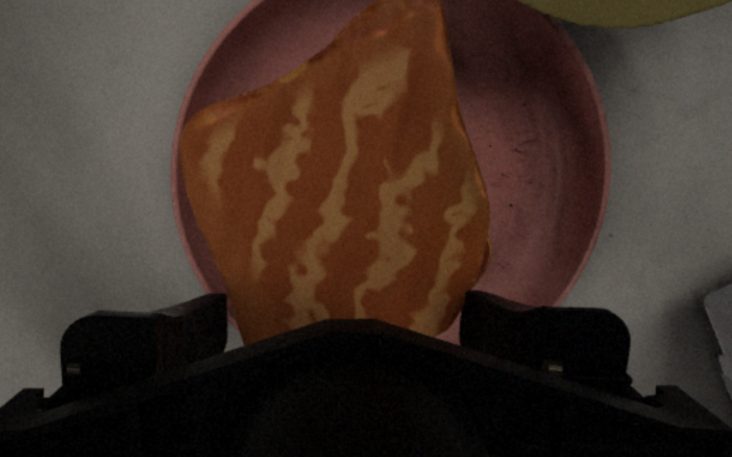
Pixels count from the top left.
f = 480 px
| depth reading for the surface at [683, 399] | 4.6 in. |
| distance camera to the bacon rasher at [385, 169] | 6.9 in. |
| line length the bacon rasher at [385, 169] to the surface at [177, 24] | 5.8 in. |
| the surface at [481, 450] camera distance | 3.3 in. |
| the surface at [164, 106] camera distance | 9.8 in. |
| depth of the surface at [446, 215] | 7.1 in. |
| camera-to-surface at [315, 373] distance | 3.6 in. |
